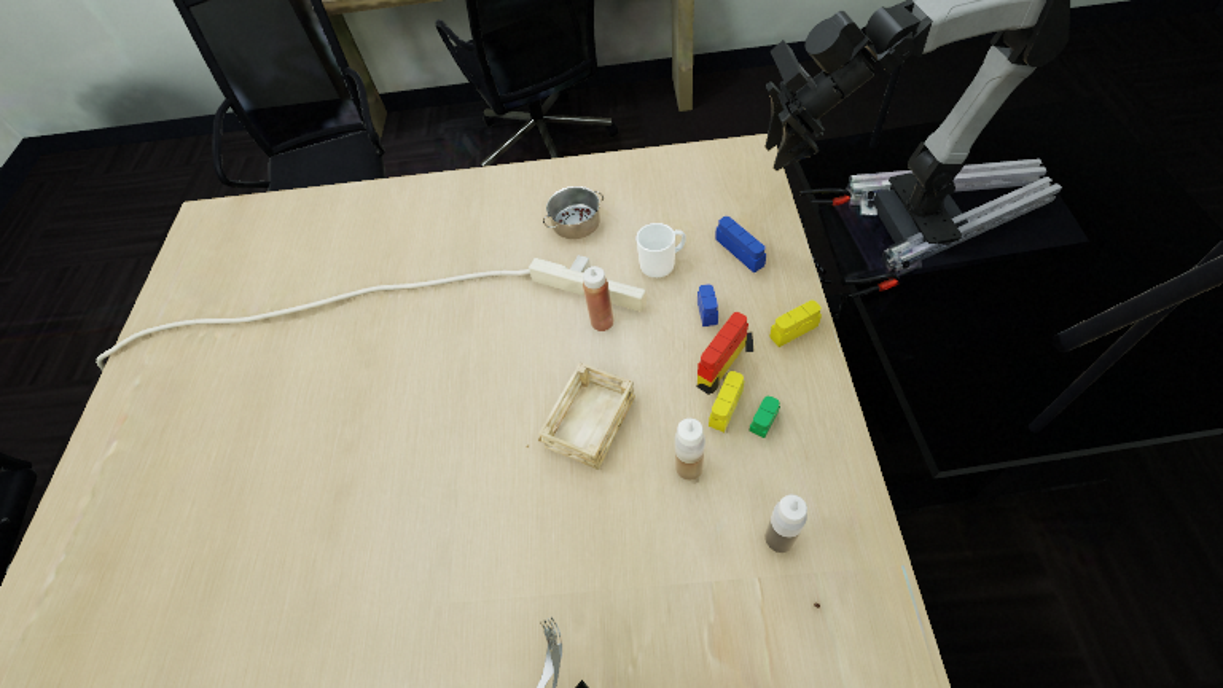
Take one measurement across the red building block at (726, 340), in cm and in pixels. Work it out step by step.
Actual span: about 13.9 cm
Edge pixels: (700, 376), (745, 315)
Span in pixels = sqrt((745 - 700)^2 + (376 - 315)^2) = 76 px
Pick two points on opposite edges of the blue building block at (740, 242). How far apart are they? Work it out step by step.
Actual span: about 13.1 cm
Edge pixels: (718, 223), (764, 264)
Span in pixels = sqrt((764 - 718)^2 + (264 - 223)^2) = 62 px
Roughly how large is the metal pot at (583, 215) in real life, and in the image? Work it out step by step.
Actual span: about 13.1 cm
Edge pixels: (546, 208), (600, 216)
Span in pixels = sqrt((600 - 546)^2 + (216 - 208)^2) = 55 px
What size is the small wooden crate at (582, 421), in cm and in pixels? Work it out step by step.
Actual span: about 16.8 cm
Edge pixels: (566, 456), (608, 372)
Span in pixels = sqrt((608 - 566)^2 + (456 - 372)^2) = 94 px
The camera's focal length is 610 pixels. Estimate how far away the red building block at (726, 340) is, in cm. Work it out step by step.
Depth = focal length * actual span / span in pixels = 610 * 13.9 / 76 = 111.6 cm
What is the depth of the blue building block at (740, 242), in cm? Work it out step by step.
Depth = focal length * actual span / span in pixels = 610 * 13.1 / 62 = 128.9 cm
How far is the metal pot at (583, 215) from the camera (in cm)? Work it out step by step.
Depth = focal length * actual span / span in pixels = 610 * 13.1 / 55 = 145.3 cm
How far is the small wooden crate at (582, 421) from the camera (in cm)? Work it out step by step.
Depth = focal length * actual span / span in pixels = 610 * 16.8 / 94 = 109.0 cm
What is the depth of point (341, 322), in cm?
133.0
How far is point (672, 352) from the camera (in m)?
1.205
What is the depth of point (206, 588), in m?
1.035
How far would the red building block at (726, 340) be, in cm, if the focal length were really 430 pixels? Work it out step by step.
Depth = focal length * actual span / span in pixels = 430 * 13.9 / 76 = 78.6 cm
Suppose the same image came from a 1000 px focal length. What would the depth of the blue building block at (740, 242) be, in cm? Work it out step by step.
Depth = focal length * actual span / span in pixels = 1000 * 13.1 / 62 = 211.3 cm
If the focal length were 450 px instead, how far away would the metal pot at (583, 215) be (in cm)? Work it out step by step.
Depth = focal length * actual span / span in pixels = 450 * 13.1 / 55 = 107.2 cm
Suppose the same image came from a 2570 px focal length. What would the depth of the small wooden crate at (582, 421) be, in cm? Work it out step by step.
Depth = focal length * actual span / span in pixels = 2570 * 16.8 / 94 = 459.3 cm
